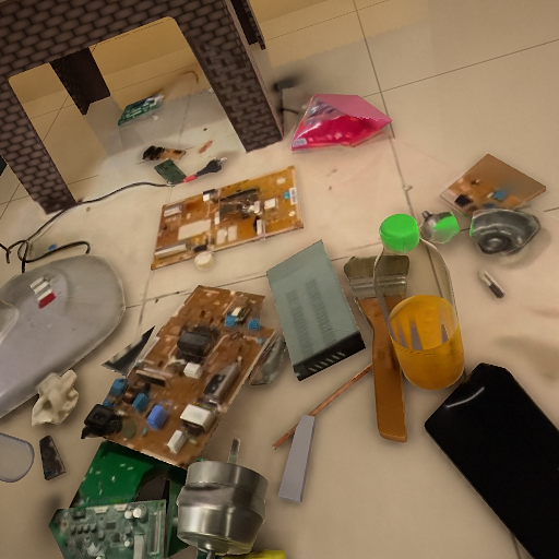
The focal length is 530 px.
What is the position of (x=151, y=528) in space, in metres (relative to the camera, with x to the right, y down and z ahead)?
(-0.120, 0.234, 0.497)

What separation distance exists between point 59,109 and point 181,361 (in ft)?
3.484

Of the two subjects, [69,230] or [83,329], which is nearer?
[83,329]

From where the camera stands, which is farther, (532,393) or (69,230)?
(69,230)

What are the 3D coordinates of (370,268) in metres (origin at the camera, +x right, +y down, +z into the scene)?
(0.115, -0.014, 0.667)

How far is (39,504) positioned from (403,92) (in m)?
0.839

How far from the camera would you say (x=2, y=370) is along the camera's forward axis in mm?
707

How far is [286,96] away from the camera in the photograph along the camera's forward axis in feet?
3.499

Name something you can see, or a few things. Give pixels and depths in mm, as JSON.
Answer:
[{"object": "juice bottle", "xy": [424, 313], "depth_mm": 448}, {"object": "brown power board", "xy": [193, 347], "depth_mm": 621}, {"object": "silver electric motor", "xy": [217, 504], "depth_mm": 451}, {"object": "orange-brown circuit board", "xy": [241, 223], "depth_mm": 824}, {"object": "pink bag", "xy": [353, 121], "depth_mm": 830}]

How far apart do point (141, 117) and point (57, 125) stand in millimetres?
287

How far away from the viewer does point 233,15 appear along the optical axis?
2.752 feet

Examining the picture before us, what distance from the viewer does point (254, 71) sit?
0.876 meters

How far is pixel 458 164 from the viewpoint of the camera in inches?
30.20

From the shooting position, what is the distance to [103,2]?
31.11 inches

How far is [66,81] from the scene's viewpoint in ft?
4.130

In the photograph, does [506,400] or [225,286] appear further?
[225,286]

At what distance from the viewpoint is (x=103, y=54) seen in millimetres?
1613

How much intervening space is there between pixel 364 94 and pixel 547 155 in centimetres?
37.3
